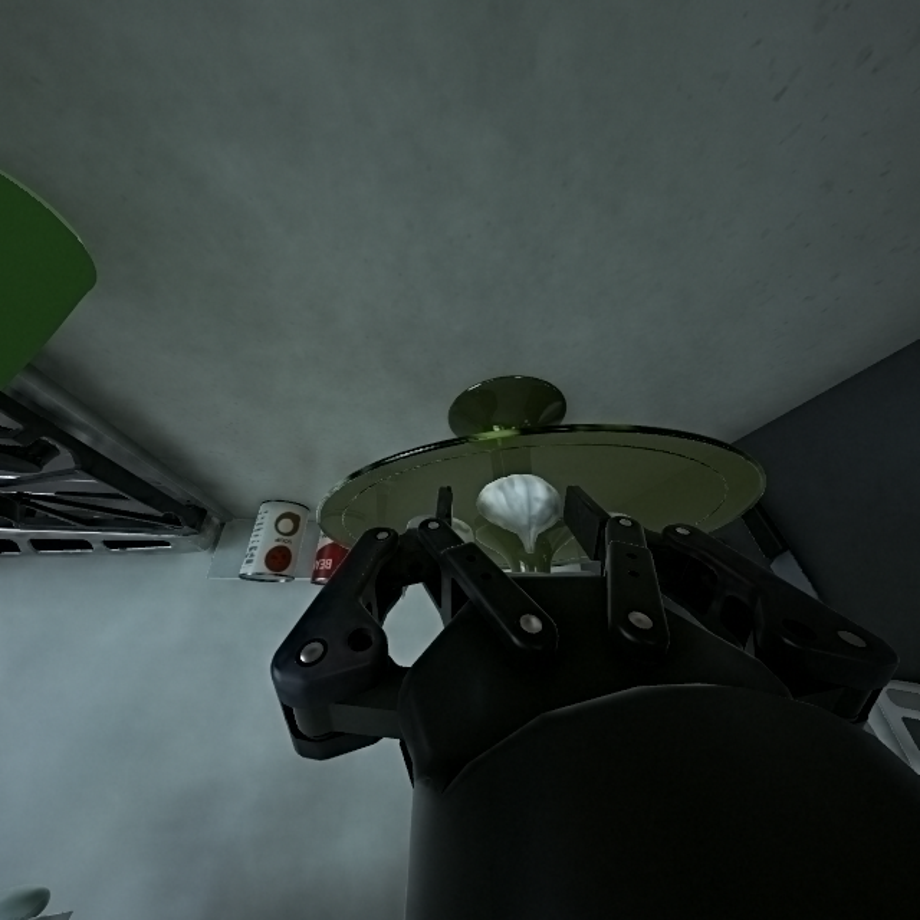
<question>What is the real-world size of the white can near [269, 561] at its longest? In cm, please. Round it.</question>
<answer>13 cm.</answer>
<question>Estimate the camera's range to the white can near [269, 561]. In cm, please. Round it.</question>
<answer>44 cm.</answer>
